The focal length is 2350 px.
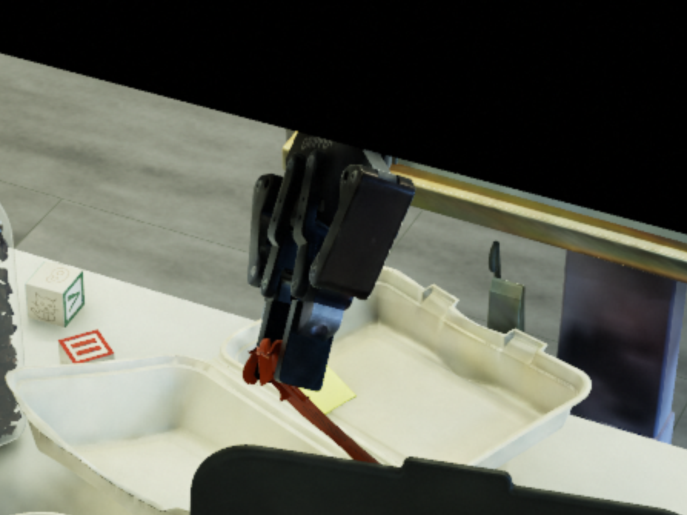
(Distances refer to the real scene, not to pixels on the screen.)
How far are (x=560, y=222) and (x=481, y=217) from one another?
6.9 centimetres

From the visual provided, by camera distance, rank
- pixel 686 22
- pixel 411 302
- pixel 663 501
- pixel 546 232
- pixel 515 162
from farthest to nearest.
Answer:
pixel 546 232 > pixel 411 302 > pixel 663 501 > pixel 515 162 > pixel 686 22

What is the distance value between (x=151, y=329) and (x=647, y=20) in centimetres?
100.7

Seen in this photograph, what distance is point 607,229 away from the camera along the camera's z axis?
1921 millimetres

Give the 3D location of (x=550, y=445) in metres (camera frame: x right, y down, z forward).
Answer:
(0.135, 0.122, 1.522)

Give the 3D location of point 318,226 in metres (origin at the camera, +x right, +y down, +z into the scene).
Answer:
(-0.011, -0.014, 1.059)

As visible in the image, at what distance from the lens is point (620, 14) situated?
638 millimetres

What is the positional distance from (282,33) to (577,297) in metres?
1.308

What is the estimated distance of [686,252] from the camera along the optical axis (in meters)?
1.897

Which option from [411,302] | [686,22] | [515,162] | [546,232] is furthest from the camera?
[546,232]

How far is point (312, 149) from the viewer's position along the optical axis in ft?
3.566

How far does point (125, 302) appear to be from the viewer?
1637 mm

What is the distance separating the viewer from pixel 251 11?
69.0cm

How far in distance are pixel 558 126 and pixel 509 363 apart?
33.38 inches

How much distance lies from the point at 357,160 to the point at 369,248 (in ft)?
0.136

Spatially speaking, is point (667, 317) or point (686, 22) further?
point (667, 317)

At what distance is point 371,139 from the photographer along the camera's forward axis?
697mm

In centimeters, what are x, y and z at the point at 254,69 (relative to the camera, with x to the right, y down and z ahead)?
(-2.7, -5.6, 70.1)

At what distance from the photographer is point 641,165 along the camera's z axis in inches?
26.03

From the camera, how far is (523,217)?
1938 millimetres

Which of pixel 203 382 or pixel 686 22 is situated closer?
pixel 686 22

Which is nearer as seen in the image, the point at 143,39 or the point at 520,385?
the point at 143,39

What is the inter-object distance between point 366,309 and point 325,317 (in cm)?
55.3
